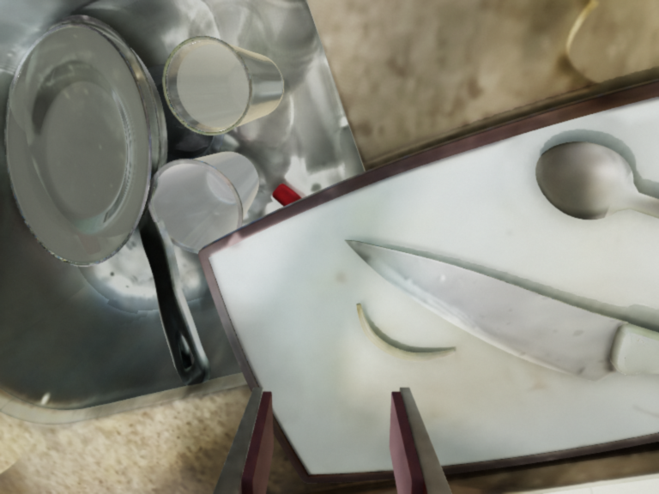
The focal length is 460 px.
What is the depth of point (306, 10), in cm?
40.3
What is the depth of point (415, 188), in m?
0.27
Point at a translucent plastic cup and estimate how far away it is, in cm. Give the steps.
Pixel: (204, 210)
Opposite edges: (158, 222), (252, 165)
Apparent size = √((252 − 158)² + (222 − 165)²) = 110 px
Real size ≈ 10.6 cm
Depth = focal length × real size / apparent size = 460 × 10.6 / 110 = 44.3 cm
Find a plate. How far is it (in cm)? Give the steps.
Pixel: (87, 104)
Opposite edges: (78, 24), (78, 265)
Apparent size = 265 − 24 = 241 px
Real size ≈ 21.7 cm
Depth = focal length × real size / apparent size = 460 × 21.7 / 241 = 41.4 cm
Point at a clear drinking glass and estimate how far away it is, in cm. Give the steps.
Pixel: (245, 81)
Opposite edges: (203, 134), (236, 46)
Apparent size = √((236 − 203)² + (134 − 46)²) = 94 px
Real size ≈ 6.8 cm
Depth = focal length × real size / apparent size = 460 × 6.8 / 94 = 33.3 cm
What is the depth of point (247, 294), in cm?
30.8
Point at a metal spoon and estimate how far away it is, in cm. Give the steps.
Pixel: (577, 165)
Opposite edges: (597, 144), (597, 219)
Apparent size = 219 − 144 = 75 px
Real size ≈ 4.1 cm
Depth = focal length × real size / apparent size = 460 × 4.1 / 75 = 25.1 cm
